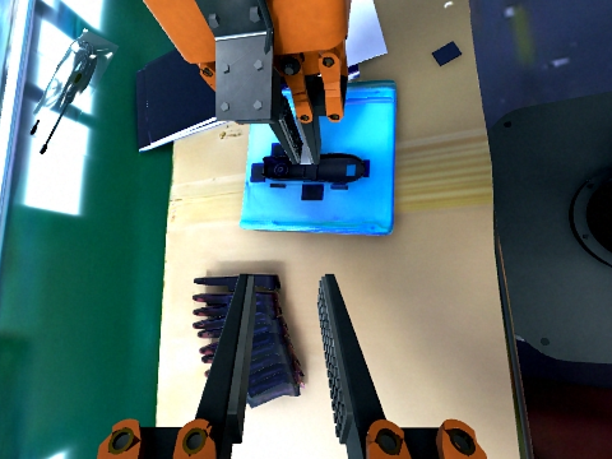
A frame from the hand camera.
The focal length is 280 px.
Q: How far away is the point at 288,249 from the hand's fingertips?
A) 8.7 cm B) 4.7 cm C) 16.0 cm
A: C
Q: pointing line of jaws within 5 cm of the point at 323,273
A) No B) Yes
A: A
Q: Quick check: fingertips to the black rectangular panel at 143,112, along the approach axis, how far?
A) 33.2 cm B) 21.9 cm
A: A
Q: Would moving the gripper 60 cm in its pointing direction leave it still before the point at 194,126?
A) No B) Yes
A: A
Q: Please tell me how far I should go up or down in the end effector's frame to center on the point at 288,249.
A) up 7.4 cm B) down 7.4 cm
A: B
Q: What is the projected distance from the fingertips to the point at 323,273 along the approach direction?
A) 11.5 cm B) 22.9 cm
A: A
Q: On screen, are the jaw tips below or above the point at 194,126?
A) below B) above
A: A
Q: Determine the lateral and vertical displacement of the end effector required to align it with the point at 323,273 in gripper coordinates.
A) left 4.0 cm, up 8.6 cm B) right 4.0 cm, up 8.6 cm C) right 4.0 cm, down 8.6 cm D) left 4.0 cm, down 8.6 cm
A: C
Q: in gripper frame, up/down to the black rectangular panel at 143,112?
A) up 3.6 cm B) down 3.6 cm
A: A
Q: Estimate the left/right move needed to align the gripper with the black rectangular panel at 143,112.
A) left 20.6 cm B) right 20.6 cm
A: A
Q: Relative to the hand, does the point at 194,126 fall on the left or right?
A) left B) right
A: A
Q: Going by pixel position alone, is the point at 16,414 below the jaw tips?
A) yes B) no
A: A
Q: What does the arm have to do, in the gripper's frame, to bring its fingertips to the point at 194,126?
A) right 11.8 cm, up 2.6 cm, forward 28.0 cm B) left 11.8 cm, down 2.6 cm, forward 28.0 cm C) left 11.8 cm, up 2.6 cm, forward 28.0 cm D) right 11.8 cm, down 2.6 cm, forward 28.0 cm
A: C
